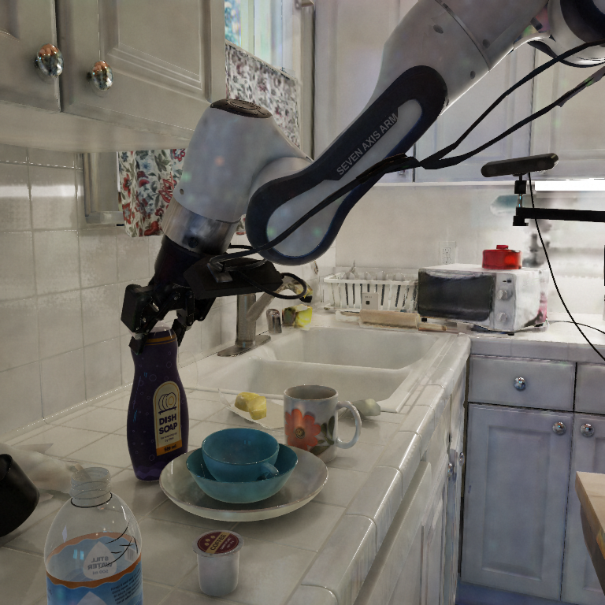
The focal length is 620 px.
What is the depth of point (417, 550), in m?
1.101
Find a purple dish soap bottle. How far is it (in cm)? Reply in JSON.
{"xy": [160, 431], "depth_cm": 84.8}
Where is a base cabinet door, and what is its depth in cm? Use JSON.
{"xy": [529, 473], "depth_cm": 187.6}
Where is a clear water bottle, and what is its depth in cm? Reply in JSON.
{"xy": [77, 574], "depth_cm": 38.4}
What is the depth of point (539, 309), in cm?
197.2
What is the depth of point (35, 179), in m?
1.037
